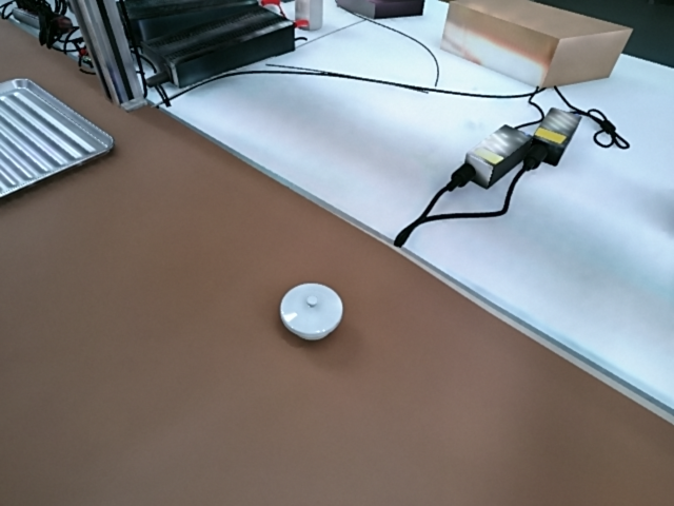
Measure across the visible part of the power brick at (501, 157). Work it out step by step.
Actual size ~ 5.3 cm
Edge pixels: (485, 138), (511, 170)
Apparent size = sqrt((511 - 485)**2 + (170 - 138)**2) = 41 px
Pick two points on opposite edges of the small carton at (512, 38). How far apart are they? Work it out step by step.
Actual size ~ 29.1 cm
Edge pixels: (445, 21), (613, 66)
Apparent size = sqrt((613 - 445)**2 + (66 - 21)**2) = 174 px
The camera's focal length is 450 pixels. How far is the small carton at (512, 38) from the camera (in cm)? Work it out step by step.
Distance = focal length * actual size / apparent size = 450 * 29.1 / 174 = 75.3 cm
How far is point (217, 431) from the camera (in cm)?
32.1
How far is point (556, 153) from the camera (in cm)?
56.0
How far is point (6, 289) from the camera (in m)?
0.400
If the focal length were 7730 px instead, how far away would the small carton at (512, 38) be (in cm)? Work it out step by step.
Distance = focal length * actual size / apparent size = 7730 * 29.1 / 174 = 1292.8 cm
